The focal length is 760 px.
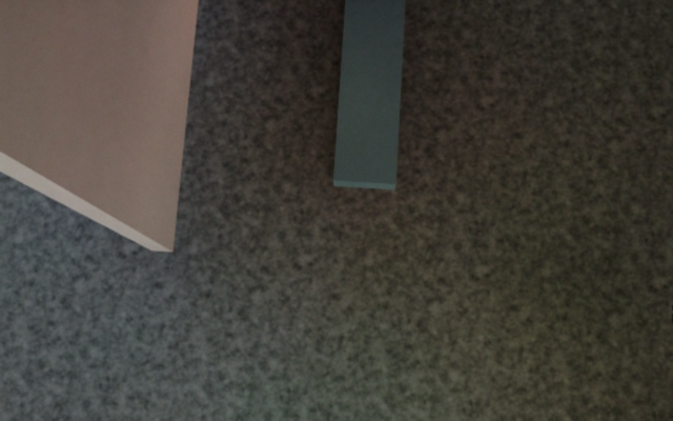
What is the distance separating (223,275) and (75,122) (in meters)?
0.355

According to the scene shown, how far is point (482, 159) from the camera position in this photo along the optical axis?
2.905ft

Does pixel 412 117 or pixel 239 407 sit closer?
pixel 239 407

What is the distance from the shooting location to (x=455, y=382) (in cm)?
84.1

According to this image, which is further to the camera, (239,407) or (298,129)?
(298,129)

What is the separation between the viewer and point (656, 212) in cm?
87.3

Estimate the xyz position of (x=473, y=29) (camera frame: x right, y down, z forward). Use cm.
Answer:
(16.4, -21.6, 91.4)

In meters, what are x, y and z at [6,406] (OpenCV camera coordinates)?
(-0.362, 0.215, 0.838)

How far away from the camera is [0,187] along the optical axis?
88.2 centimetres

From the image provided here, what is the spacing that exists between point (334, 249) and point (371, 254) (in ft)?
0.138

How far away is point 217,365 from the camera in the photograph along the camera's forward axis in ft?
2.772

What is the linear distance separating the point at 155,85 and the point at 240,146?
164 mm

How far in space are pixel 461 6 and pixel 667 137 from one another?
286 millimetres

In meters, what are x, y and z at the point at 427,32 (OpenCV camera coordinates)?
(0.109, -0.213, 0.914)

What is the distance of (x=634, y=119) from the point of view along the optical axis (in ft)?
2.930

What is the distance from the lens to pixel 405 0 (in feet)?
2.916

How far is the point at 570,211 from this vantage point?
34.41 inches

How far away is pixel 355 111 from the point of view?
0.865 metres

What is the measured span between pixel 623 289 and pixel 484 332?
0.538 feet

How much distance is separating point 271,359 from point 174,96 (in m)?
0.307
